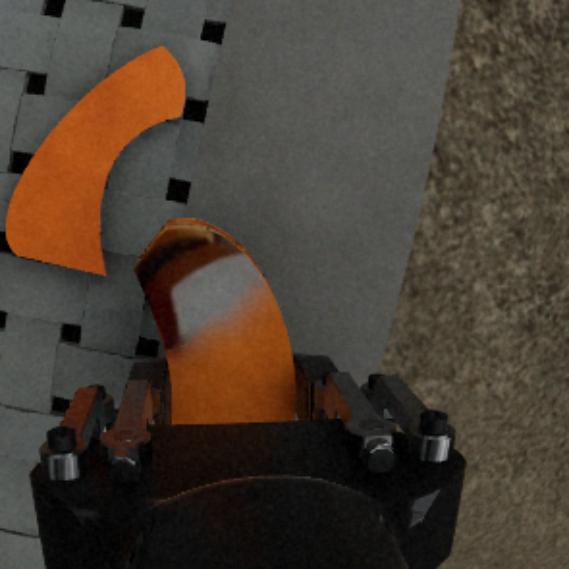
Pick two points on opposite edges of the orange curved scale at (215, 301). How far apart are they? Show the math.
Real size ≈ 3.7 cm
Opposite edges: (162, 339), (279, 311)
Apparent size = sqrt((279 - 162)^2 + (339 - 311)^2) = 120 px
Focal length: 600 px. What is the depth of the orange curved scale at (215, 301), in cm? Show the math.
Distance = focal length * real size / apparent size = 600 * 3.7 / 120 = 18.5 cm
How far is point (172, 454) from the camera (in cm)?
12.7
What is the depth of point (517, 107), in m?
0.605
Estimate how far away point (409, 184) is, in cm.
24.1
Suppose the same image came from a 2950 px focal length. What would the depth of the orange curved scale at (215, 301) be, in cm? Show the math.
Distance = focal length * real size / apparent size = 2950 * 3.7 / 120 = 91.0 cm
